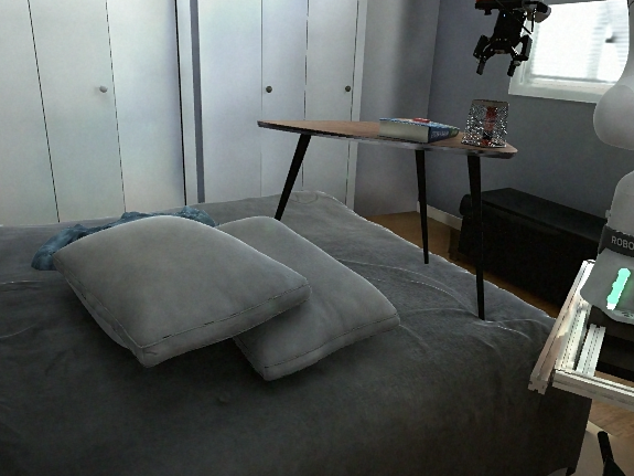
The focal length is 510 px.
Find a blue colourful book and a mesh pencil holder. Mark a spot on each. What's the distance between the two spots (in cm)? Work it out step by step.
Blue colourful book: pixel (411, 128), depth ~ 142.3 cm
Mesh pencil holder: pixel (486, 103), depth ~ 138.8 cm
Gap across the image ~ 20.7 cm
Depth gap = 142.3 - 138.8 = 3.5 cm
Distance = sqrt(gap across the image**2 + depth gap**2) = sqrt(20.7**2 + 3.5**2) = 21.0 cm
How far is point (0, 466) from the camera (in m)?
0.876
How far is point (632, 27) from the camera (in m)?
0.843
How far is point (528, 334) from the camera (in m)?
1.412
